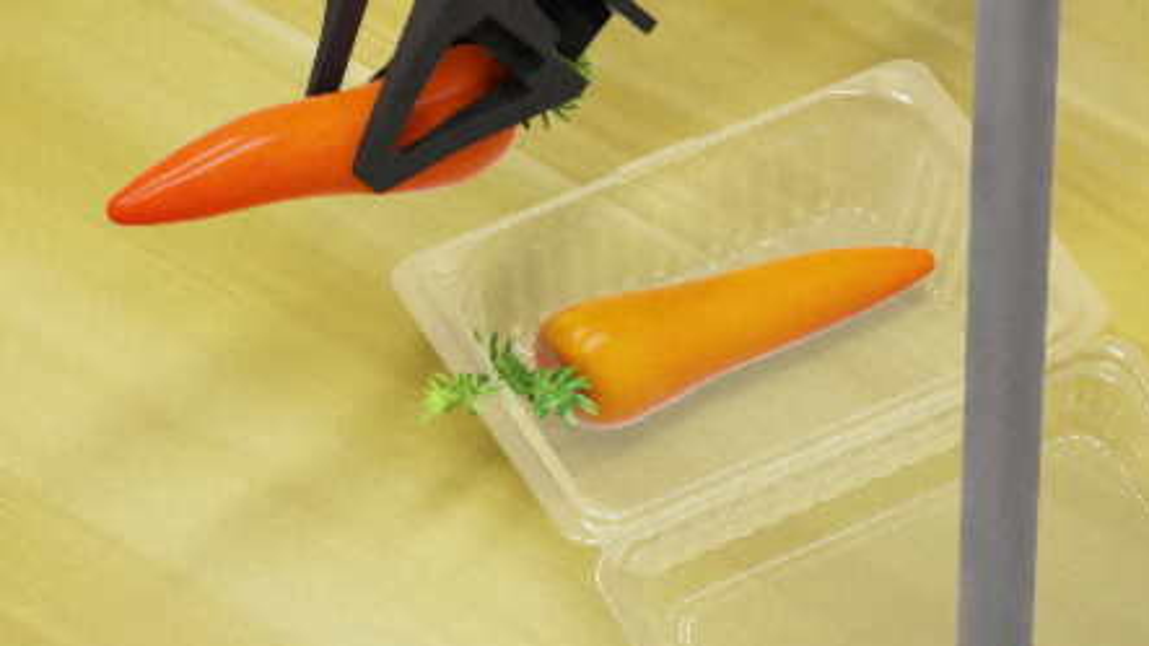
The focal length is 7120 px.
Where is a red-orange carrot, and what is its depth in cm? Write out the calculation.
Location: (201, 177)
Opposite edges: (240, 116), (254, 207)
Apparent size = √((254 - 240)² + (207 - 116)²) = 92 px
Physical size ≈ 3.0 cm
Distance = focal length · physical size / apparent size = 7120 · 3.0 / 92 = 232.2 cm
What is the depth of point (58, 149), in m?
2.524
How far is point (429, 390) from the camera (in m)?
2.459
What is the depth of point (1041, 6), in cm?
165.7
